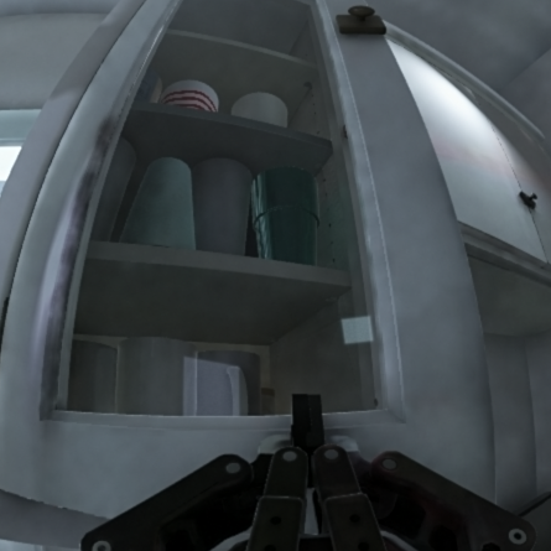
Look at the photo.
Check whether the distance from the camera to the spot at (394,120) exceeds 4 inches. yep
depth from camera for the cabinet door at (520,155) It's about 28.1 inches away.
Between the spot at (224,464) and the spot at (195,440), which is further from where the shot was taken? The spot at (195,440) sits farther back.
